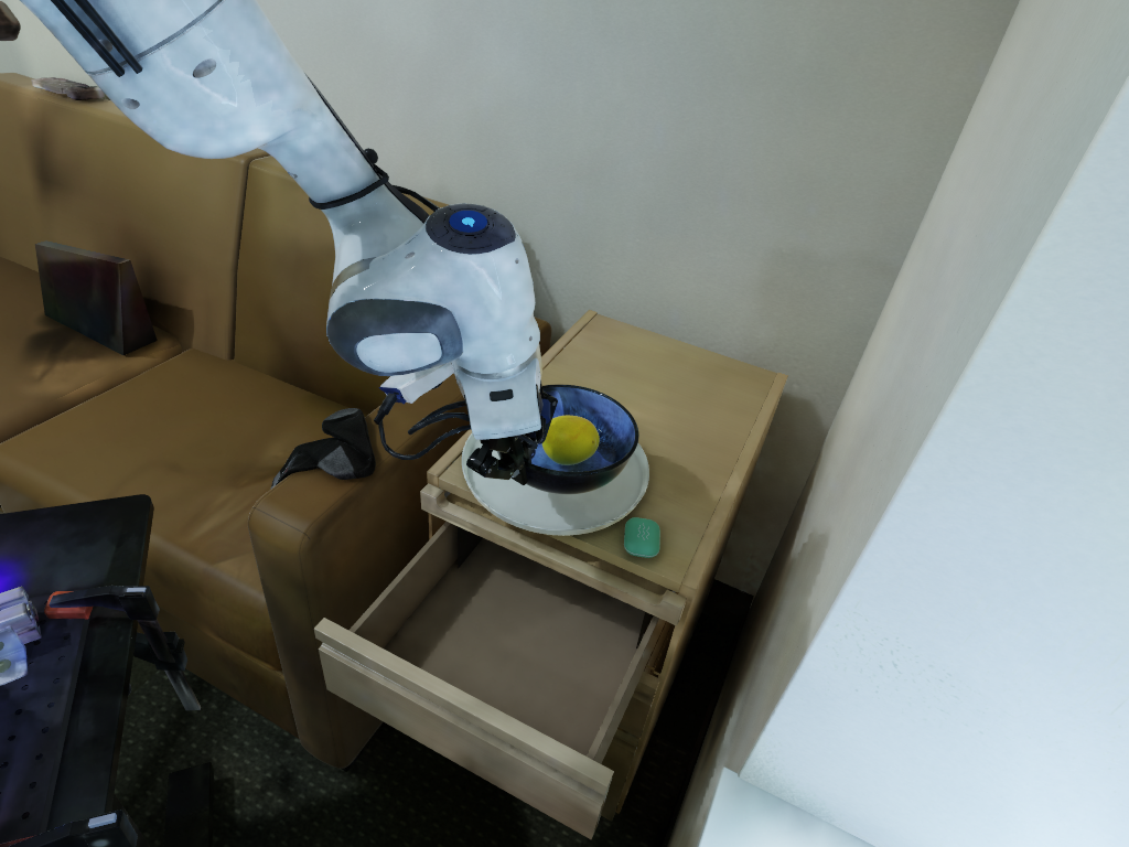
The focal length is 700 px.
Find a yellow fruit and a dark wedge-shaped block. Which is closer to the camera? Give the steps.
Yellow fruit: pixel (582, 441), depth ≈ 85.6 cm
Dark wedge-shaped block: pixel (120, 311), depth ≈ 150.8 cm
Depths: 85.6 < 150.8
Answer: yellow fruit
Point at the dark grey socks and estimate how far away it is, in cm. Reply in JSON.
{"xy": [337, 452], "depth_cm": 100.8}
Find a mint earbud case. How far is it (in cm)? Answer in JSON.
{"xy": [635, 533], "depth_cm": 88.9}
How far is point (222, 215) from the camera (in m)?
1.509
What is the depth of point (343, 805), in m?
1.293
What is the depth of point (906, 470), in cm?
41.4
